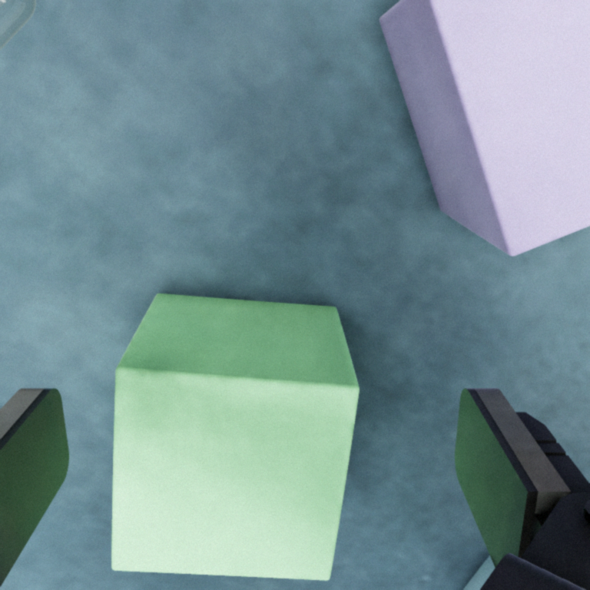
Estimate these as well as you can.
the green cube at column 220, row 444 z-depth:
17.2 cm
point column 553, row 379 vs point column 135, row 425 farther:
Point column 553, row 379
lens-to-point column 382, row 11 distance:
19.6 cm
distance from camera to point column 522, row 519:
9.3 cm
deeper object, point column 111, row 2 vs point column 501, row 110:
Point column 111, row 2
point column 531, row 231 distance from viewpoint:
15.1 cm
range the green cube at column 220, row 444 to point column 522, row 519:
9.8 cm
